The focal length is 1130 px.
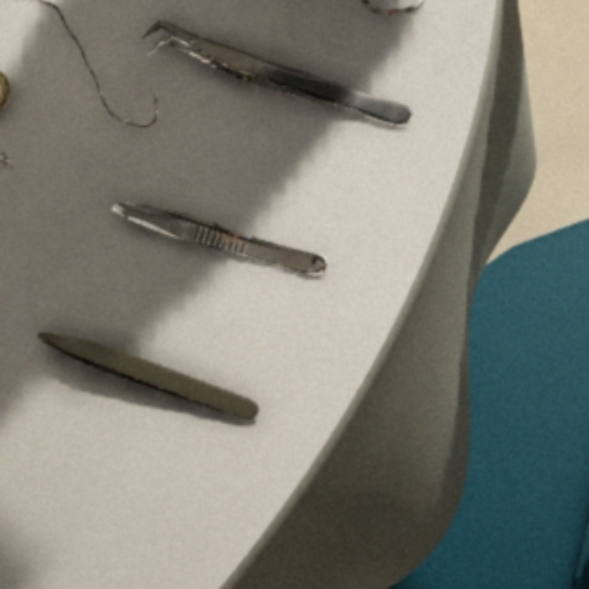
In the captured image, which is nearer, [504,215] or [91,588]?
[91,588]

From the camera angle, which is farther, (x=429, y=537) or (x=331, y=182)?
(x=429, y=537)

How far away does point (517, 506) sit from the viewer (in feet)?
2.896

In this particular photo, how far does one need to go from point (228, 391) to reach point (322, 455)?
4.1cm

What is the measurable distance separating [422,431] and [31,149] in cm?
21.9

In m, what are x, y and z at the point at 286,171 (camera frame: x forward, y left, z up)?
(0.448, 0.003, 0.049)

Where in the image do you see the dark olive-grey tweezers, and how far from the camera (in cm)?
(111,362), 41.6 cm

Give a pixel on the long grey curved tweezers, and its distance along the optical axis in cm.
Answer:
(257, 66), 45.6 cm

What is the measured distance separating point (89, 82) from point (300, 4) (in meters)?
0.095

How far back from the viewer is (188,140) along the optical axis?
1.500ft

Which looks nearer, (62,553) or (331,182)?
(62,553)

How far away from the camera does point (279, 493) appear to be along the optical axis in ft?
1.325

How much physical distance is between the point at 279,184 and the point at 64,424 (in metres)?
0.124

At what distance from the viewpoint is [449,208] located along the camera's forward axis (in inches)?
17.31

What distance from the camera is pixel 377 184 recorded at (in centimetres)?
44.3

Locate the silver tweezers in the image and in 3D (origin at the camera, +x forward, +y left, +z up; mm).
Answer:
(215, 231), at (438, 31, 24)

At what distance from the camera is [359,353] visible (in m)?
0.419

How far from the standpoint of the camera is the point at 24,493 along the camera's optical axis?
0.412 m

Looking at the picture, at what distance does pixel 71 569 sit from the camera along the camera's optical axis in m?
0.401

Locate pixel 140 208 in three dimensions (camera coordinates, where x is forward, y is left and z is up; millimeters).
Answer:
(443, 60, 34)
